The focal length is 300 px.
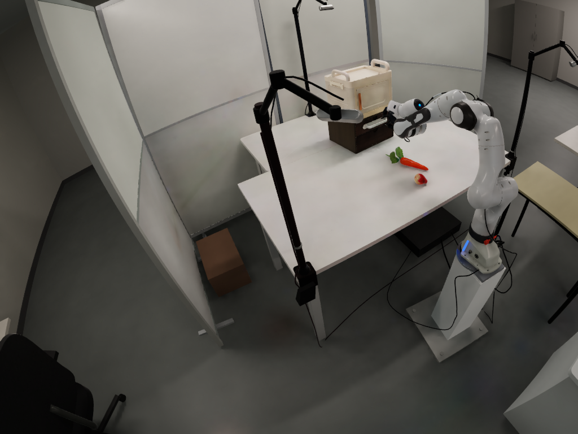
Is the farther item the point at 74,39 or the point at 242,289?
the point at 242,289

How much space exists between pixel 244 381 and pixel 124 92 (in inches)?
76.82

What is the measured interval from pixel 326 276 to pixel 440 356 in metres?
0.958

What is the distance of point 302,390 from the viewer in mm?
1487

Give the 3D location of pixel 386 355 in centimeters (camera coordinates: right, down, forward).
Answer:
(57.0, 80.8, 155.4)

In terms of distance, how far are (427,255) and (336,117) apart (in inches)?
72.47

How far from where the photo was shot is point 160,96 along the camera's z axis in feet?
5.724

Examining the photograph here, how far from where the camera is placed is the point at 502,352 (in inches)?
53.33

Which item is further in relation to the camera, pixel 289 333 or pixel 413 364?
pixel 289 333

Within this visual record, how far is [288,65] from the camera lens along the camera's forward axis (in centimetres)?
205.0

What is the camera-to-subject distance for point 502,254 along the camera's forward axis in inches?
73.42

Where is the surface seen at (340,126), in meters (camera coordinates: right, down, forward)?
(0.318, -0.554, 1.758)

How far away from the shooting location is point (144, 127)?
71.04 inches

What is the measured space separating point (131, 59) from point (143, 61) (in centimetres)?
8.2

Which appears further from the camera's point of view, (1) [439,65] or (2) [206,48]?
(1) [439,65]

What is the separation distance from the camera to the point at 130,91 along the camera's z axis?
63.96 inches

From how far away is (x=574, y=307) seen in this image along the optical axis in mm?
1362
